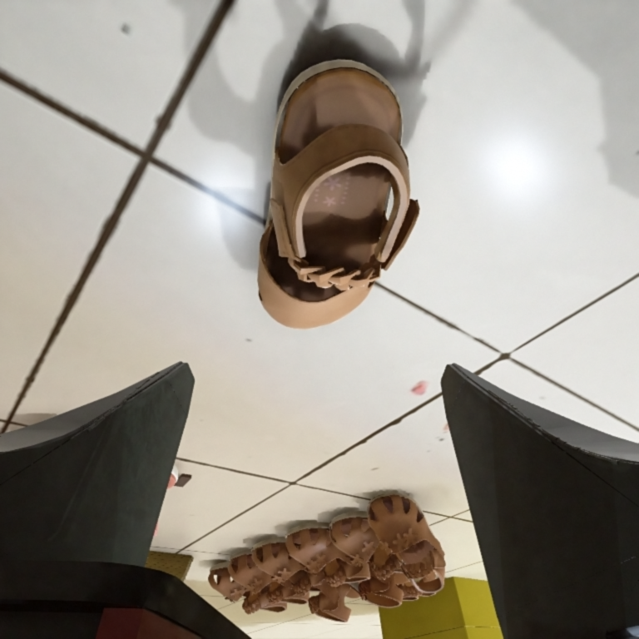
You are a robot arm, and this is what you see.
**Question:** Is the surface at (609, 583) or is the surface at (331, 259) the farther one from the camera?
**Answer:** The surface at (331, 259)

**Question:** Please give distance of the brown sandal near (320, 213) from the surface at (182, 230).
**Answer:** 8.0 cm

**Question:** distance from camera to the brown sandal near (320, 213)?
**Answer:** 22.9 cm

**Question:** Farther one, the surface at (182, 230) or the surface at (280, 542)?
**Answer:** The surface at (280, 542)

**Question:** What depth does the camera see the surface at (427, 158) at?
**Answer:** 22.8 cm

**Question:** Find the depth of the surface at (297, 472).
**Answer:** 51.1 cm

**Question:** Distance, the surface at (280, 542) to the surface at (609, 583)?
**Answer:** 68.9 cm

